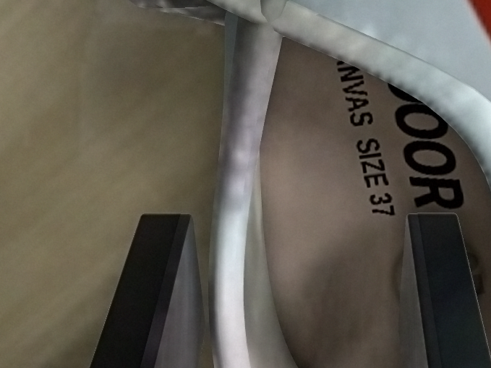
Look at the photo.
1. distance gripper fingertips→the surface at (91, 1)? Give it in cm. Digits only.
8
